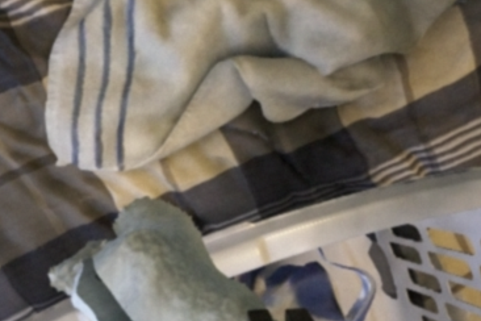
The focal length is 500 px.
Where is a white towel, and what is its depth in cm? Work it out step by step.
Pixel: (137, 20)
Edge pixels: (54, 42), (419, 42)
Apparent span = 419 - 54 = 365 px
Actual span ~ 34.6 cm
Depth = focal length * actual span / apparent span = 500 * 34.6 / 365 = 47.4 cm
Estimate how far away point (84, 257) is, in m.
0.220
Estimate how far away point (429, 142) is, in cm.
55.7
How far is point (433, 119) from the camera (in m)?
0.562
